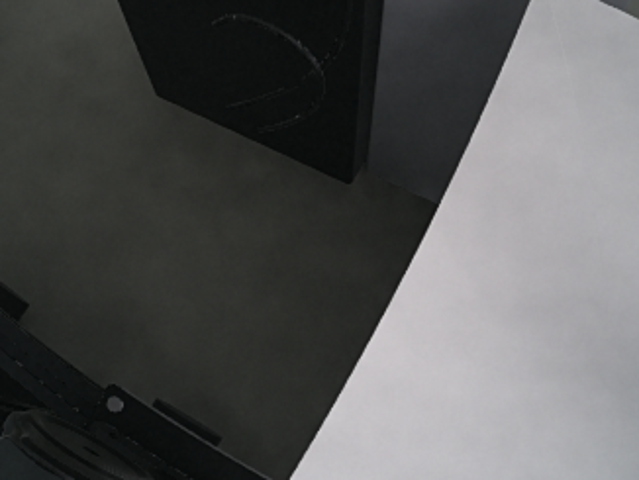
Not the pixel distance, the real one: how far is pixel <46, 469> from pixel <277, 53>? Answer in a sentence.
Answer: The distance separating pixel <46, 469> and pixel <277, 53> is roughly 86.8 centimetres.
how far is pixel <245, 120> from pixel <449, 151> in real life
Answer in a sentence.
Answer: As the crow flies, pixel <449, 151> to pixel <245, 120> is 44.8 centimetres.
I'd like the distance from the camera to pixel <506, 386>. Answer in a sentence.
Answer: The image puts pixel <506, 386> at a depth of 34.0 centimetres.
